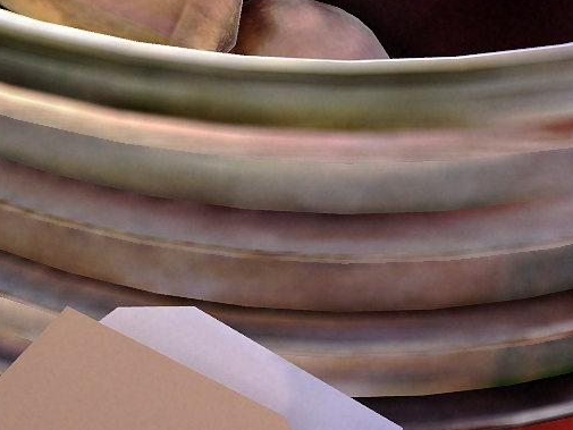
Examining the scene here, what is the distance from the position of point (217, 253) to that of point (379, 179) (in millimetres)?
27

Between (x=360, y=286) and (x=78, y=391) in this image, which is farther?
(x=360, y=286)

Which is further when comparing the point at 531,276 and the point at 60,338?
the point at 531,276

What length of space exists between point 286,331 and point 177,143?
5.9 centimetres

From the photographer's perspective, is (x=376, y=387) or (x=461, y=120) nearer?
(x=461, y=120)

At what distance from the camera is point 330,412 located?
0.31m

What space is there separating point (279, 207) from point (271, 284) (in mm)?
22

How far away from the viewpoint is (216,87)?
31.7 centimetres

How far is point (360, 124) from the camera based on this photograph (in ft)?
1.04

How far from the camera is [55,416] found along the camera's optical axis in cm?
30.7

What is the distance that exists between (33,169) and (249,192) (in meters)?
0.03

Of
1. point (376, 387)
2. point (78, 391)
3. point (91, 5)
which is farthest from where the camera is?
point (91, 5)

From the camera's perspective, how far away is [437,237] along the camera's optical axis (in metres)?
0.35

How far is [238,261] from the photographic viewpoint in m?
0.36

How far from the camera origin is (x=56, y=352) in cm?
31.2

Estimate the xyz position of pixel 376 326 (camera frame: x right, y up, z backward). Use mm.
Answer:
(14, -17, -373)

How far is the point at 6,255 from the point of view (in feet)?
1.26

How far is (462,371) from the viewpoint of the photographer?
393 mm

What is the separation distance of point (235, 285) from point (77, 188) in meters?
0.03

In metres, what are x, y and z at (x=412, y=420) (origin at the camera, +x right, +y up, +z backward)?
(0.020, -0.033, -0.396)

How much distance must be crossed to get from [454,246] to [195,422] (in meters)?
0.06

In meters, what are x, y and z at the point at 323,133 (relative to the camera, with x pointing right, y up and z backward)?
(0.005, 0.011, -0.317)

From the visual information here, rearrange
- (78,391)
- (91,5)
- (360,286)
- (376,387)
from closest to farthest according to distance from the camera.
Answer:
(78,391), (360,286), (376,387), (91,5)
